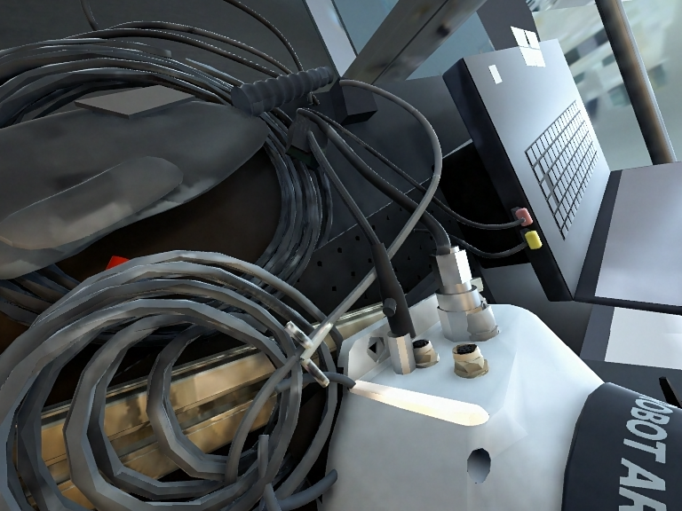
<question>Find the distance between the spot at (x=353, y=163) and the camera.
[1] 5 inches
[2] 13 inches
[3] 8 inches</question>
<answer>3</answer>
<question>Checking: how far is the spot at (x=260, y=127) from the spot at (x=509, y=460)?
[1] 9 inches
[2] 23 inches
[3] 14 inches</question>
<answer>1</answer>
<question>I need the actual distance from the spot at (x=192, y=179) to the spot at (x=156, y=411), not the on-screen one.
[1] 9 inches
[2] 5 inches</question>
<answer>2</answer>
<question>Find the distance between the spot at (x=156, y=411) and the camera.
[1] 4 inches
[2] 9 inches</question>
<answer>1</answer>
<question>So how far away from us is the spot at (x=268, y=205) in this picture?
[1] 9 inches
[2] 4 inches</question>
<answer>1</answer>
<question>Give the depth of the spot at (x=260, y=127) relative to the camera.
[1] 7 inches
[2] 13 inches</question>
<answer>1</answer>
